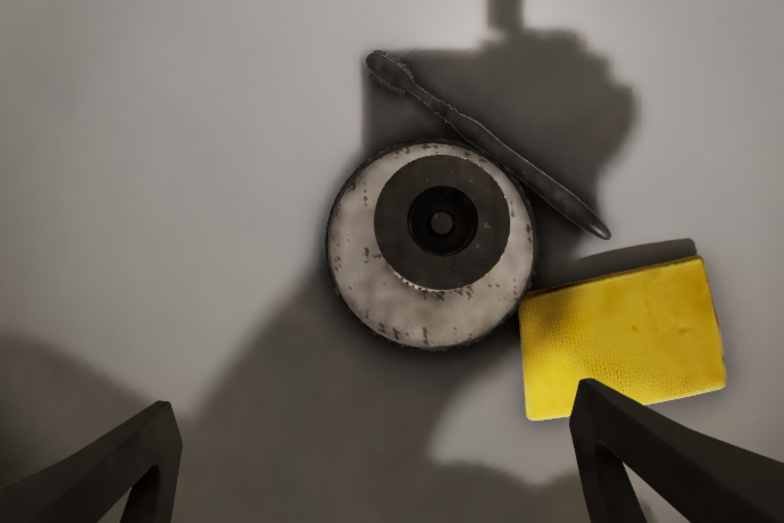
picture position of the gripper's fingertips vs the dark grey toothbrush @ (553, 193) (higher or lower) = Lower.
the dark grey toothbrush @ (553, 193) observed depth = 31.9 centimetres.
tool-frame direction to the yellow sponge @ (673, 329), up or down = Down.
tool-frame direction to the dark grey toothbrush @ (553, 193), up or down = Down.
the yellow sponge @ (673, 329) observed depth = 25.9 centimetres.
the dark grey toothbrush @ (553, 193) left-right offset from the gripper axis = 11.4 centimetres to the right.
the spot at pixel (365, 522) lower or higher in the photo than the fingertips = Lower.
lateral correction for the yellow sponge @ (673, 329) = Right.
